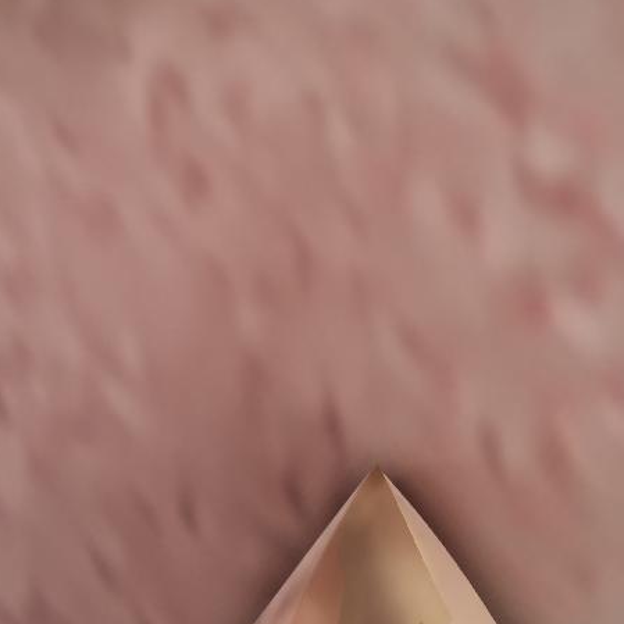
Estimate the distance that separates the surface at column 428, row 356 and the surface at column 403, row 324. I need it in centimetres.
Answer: 0.5 centimetres.
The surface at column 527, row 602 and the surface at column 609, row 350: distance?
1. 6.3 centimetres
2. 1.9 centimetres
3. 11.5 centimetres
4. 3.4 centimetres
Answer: 4.
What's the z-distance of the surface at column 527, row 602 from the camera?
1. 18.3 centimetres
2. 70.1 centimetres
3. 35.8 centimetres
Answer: 1.
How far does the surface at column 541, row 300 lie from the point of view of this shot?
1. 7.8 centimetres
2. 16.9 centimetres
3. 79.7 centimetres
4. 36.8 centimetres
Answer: 2.
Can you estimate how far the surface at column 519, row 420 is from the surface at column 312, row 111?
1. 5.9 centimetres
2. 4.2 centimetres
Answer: 2.
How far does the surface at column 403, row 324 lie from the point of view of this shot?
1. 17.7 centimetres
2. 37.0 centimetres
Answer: 1.
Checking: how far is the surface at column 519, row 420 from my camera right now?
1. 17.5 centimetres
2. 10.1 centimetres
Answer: 1.
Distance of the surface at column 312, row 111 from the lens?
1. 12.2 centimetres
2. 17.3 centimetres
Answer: 2.
